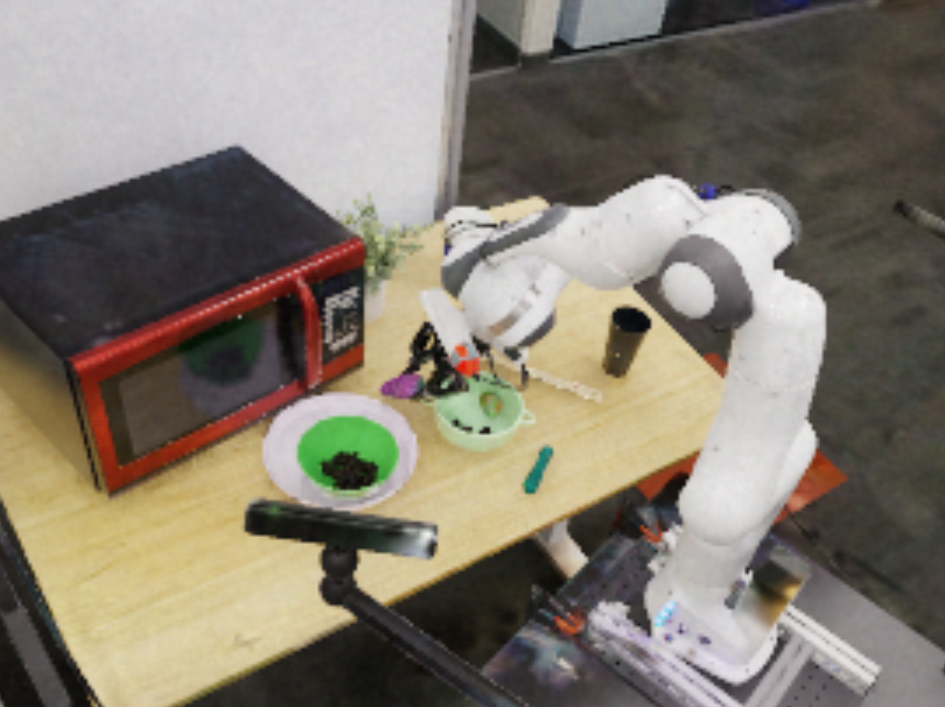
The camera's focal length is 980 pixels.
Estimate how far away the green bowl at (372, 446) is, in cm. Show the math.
Actual span ≈ 15.8 cm
Edge pixels: (297, 458), (399, 458)
Apparent span = 399 - 297 = 102 px
Depth = focal length · actual span / apparent span = 980 · 15.8 / 102 = 151.8 cm
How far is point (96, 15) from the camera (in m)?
1.448
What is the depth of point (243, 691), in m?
2.167
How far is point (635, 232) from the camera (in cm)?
118.4
